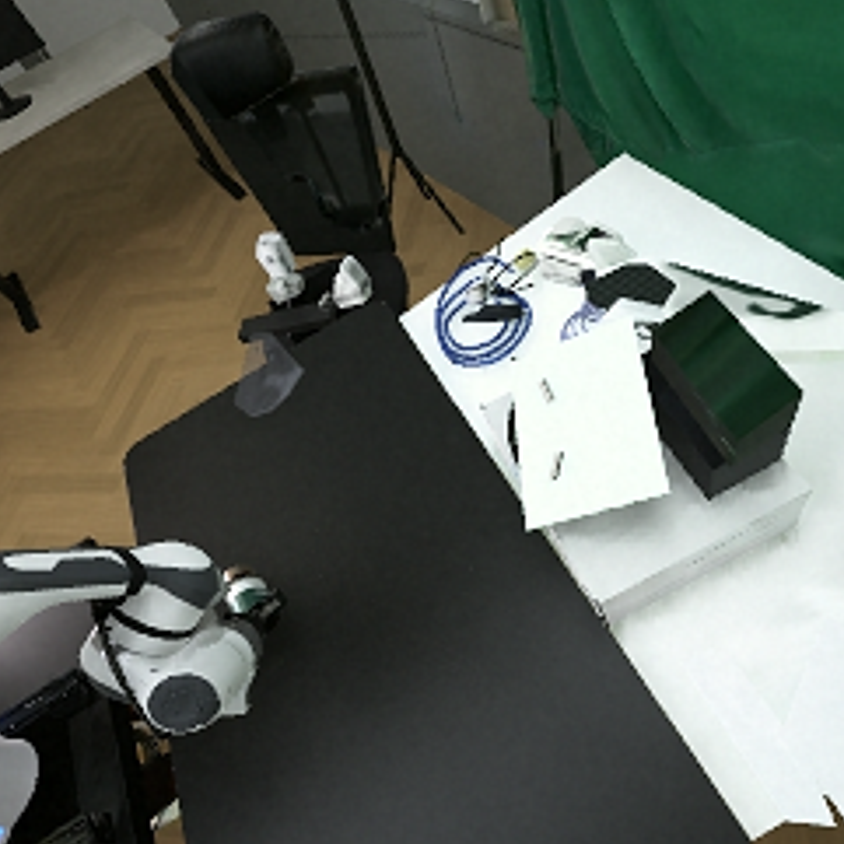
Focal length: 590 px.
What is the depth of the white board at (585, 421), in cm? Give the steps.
Physical size ≈ 20.5 cm
Opposite edges: (518, 436), (651, 407)
Size in the image = sqrt((651 - 518)^2 + (436 - 407)^2) = 136 px
Distance from the camera = focal length * physical size / size in the image = 590 * 20.5 / 136 = 88.9 cm
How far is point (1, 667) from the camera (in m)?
1.082
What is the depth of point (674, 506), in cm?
87.1
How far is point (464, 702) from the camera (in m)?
0.883
